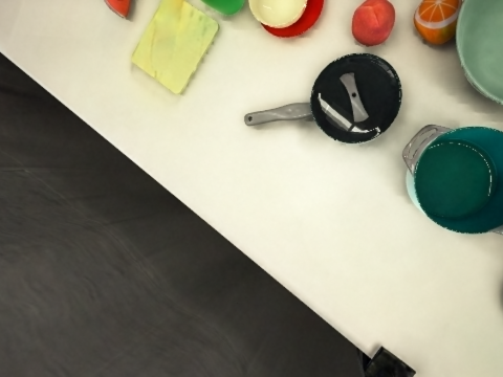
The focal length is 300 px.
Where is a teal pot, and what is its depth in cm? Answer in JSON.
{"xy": [446, 180], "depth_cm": 39.1}
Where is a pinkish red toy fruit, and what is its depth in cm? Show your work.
Position in the image: (368, 18)
Edge pixels: (352, 23), (394, 23)
Span in pixels = 394 - 352 = 42 px
True span: about 4.9 cm
Distance from the camera = focal length * true span / span in pixels = 300 * 4.9 / 42 = 35.0 cm
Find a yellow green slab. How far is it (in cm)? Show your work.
Position in the image: (173, 25)
Edge pixels: (153, 77), (195, 7)
Span in pixels = sqrt((195 - 153)^2 + (77 - 7)^2) = 82 px
True span: about 12.4 cm
Distance from the camera = focal length * true span / span in pixels = 300 * 12.4 / 82 = 45.4 cm
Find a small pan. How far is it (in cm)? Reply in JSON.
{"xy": [285, 114], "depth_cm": 41.6}
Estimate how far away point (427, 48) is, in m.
0.39
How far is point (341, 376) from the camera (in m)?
0.71
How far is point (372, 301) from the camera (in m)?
0.42
